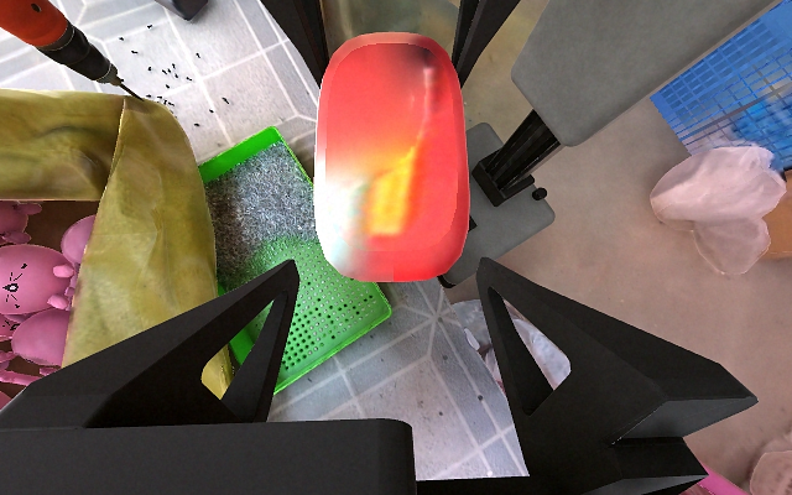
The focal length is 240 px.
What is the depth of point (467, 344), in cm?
26.7
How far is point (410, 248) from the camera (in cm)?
12.3
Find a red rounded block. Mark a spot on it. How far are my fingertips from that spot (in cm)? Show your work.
Where the fingertips would meet: at (388, 268), depth ≈ 11.9 cm
Red rounded block: at (384, 149), depth ≈ 13.1 cm
Forward = object depth − fingertip depth = 13.1 − 11.9 = 1.2 cm
Right of the fingertips ≈ -0.3 cm
Down from the fingertips ≈ -6.4 cm
Straight-line distance = √(forward² + right² + down²) = √(1.2² + (-0.3)² + (-6.4)²) = 6.5 cm
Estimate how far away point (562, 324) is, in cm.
6.5
